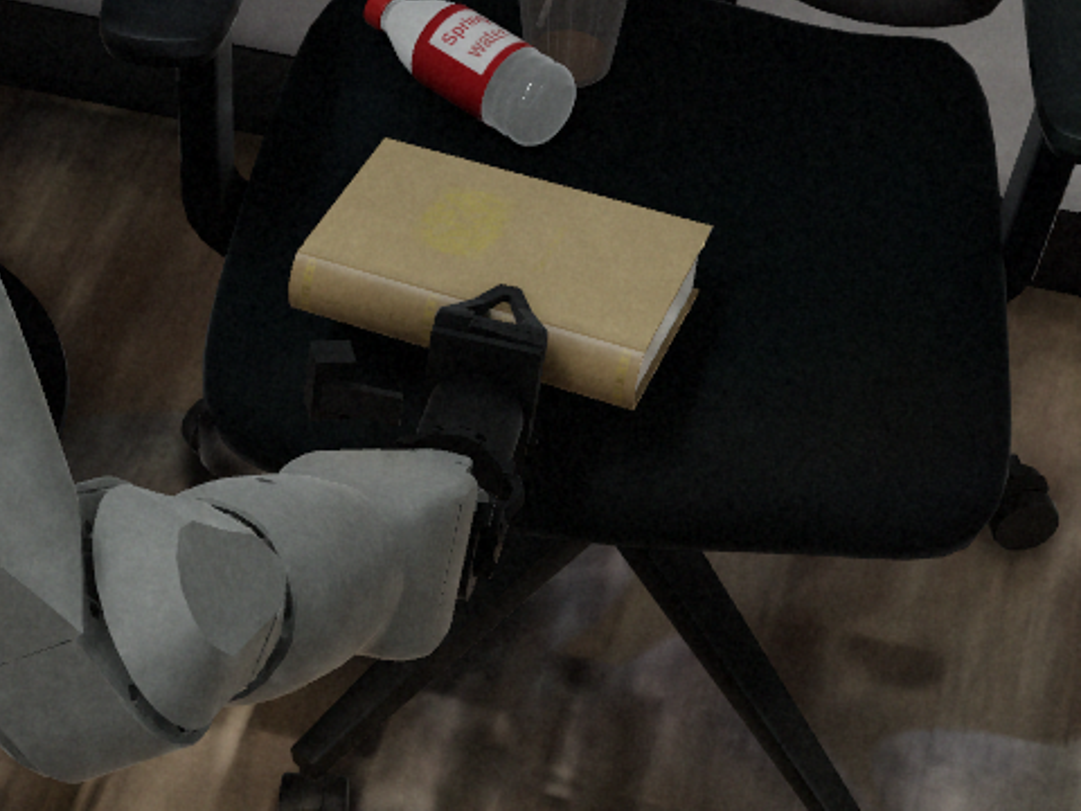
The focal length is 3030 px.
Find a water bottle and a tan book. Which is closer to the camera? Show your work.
Water bottle: pixel (462, 61), depth ≈ 208.0 cm
Tan book: pixel (388, 233), depth ≈ 188.9 cm
Compare the depths: 188.9 < 208.0
Answer: tan book
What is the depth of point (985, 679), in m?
2.317
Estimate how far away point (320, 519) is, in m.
1.415
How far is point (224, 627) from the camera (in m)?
1.255
